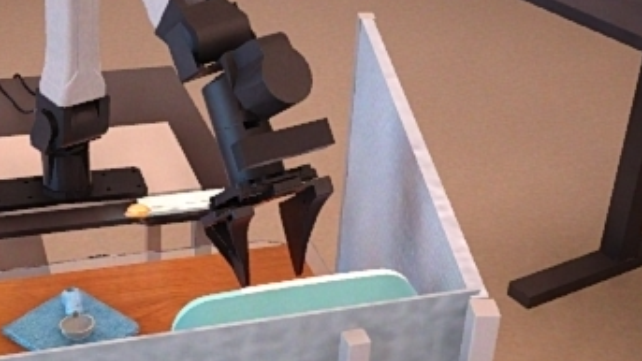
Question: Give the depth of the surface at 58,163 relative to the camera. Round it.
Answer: 135 centimetres.

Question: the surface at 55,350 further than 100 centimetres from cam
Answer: Nope.

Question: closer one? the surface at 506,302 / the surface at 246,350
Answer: The surface at 246,350.

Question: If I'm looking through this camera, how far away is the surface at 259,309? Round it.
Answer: 94 centimetres.

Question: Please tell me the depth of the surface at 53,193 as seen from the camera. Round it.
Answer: 136 centimetres.

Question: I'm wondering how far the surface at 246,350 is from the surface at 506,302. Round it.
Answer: 175 centimetres.

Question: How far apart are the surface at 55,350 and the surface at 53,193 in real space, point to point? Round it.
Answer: 60 centimetres.

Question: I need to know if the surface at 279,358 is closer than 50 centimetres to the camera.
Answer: Nope.

